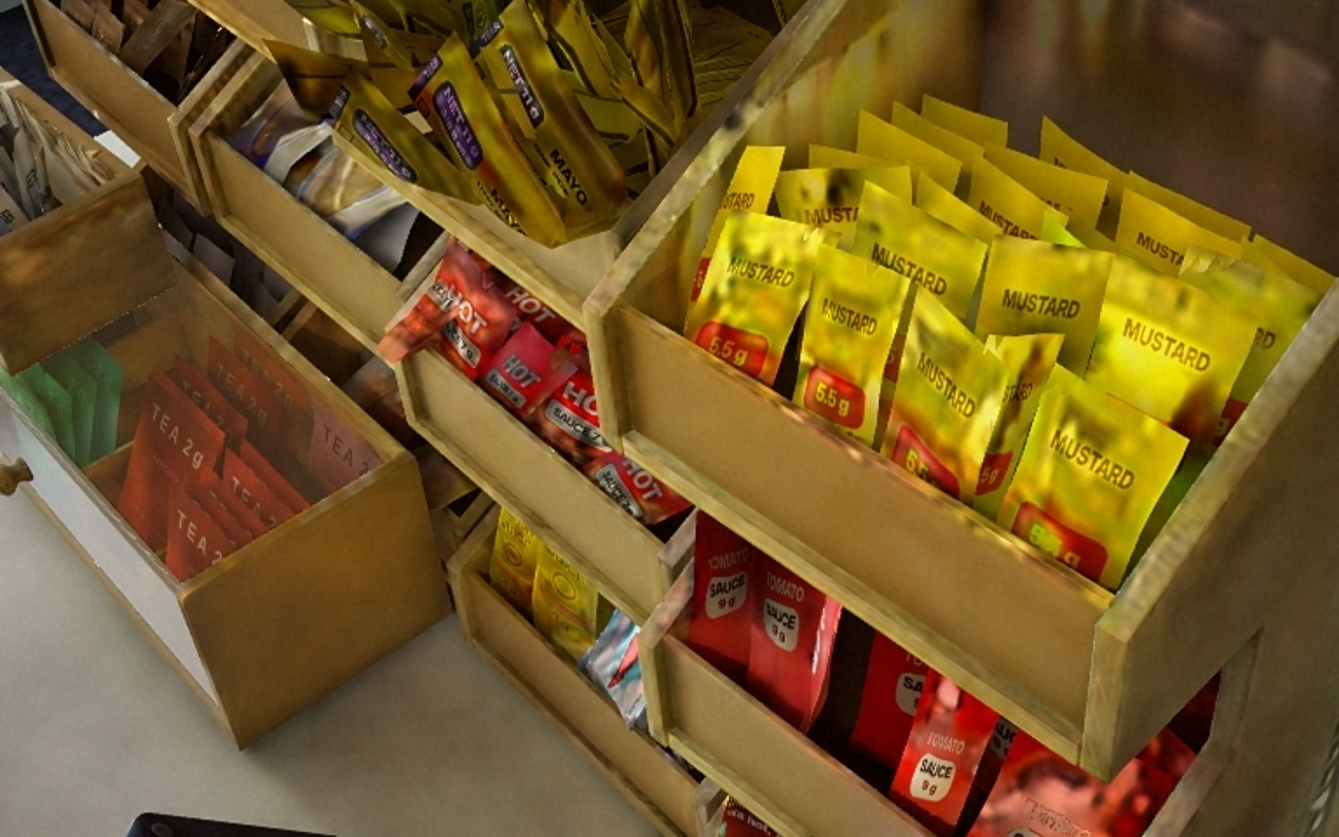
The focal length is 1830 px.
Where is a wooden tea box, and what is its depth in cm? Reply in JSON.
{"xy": [161, 382], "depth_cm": 78.0}
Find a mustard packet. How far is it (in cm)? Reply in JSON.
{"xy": [956, 367], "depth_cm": 41.1}
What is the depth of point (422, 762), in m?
0.744
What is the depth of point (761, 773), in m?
0.546
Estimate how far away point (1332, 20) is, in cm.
43.5
